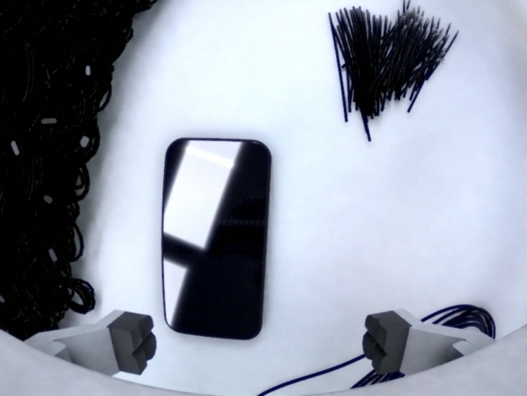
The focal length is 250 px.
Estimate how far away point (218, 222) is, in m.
0.158
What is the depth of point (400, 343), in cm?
6.3
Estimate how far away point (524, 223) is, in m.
0.175
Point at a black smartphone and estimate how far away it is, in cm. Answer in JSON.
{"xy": [206, 199], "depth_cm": 15.8}
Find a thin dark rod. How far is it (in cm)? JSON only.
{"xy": [338, 62], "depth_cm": 16.7}
